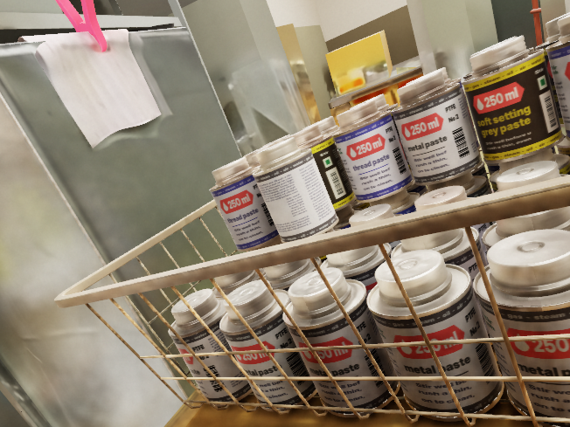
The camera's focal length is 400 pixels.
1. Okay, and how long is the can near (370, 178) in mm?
99
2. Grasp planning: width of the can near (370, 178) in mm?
62
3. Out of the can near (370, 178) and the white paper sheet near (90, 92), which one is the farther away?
white paper sheet
